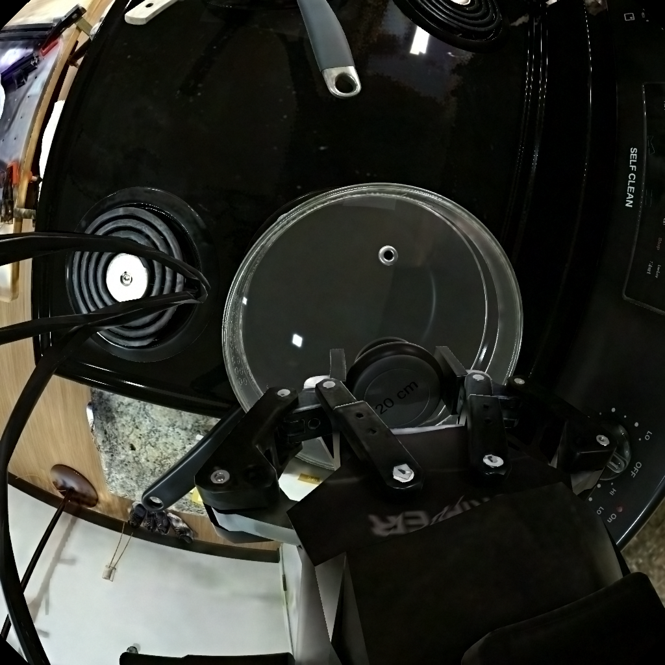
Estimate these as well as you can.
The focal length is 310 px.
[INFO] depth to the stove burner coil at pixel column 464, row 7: 21.0 cm
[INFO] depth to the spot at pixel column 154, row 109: 22.4 cm
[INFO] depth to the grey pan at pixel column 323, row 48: 16.7 cm
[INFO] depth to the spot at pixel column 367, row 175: 28.8 cm
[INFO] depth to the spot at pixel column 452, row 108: 27.4 cm
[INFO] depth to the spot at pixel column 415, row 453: 8.7 cm
